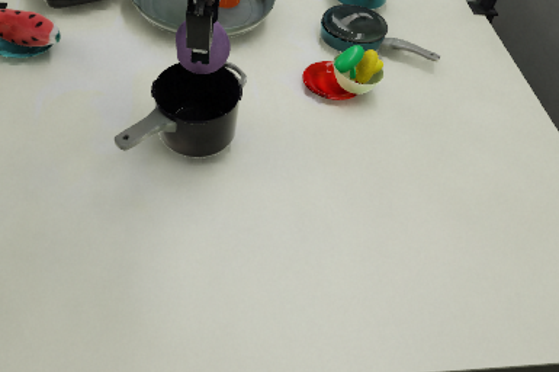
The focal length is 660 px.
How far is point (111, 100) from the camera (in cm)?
95.5
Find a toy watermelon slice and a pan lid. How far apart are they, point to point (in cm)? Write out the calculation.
Toy watermelon slice: pixel (28, 32), depth ≈ 97.5 cm
Pan lid: pixel (368, 26), depth ≈ 110.7 cm
Gap across the image ≈ 52.3 cm
Depth gap = 110.7 - 97.5 = 13.2 cm
Total distance = √(gap across the image² + depth gap²) = √(52.3² + 13.2²) = 53.9 cm
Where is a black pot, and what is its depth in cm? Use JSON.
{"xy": [202, 99], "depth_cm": 94.4}
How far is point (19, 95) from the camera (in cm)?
93.9
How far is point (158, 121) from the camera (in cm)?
82.8
